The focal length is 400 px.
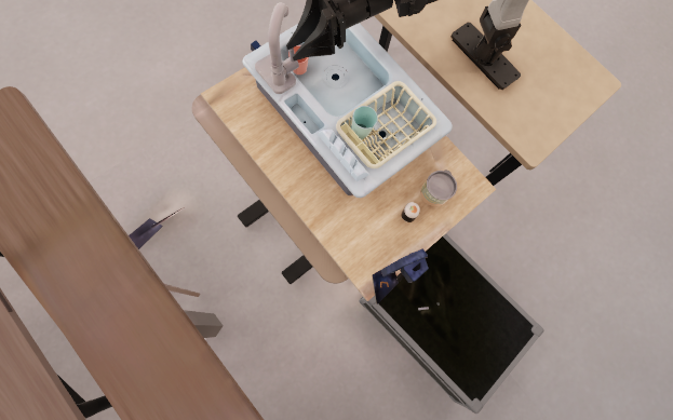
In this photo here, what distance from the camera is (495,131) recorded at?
98.4cm

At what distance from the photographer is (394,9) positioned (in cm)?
106.0

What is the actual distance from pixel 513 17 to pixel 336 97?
417 mm

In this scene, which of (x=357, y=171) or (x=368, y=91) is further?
(x=368, y=91)

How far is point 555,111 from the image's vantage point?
1008 mm

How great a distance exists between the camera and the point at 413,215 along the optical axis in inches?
33.15

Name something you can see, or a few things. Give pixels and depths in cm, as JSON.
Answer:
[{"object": "blue toy sink", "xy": [331, 97], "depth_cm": 91.2}, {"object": "blue clamp", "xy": [381, 280], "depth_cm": 82.9}, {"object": "yellow dish rack", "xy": [344, 130], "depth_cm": 84.9}]

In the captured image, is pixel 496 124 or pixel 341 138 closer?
pixel 341 138

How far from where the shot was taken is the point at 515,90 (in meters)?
1.018

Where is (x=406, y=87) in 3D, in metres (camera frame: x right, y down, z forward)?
(0.151, -0.262, 0.860)

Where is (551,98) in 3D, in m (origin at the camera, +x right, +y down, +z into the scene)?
(0.555, -0.287, 1.018)

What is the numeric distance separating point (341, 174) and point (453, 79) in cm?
43.9

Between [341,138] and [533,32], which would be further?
[533,32]

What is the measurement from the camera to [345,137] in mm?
820

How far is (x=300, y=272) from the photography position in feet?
4.805

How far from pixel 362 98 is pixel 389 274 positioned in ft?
1.311

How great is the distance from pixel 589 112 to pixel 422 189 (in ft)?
1.723

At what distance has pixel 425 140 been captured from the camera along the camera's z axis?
83.7 centimetres
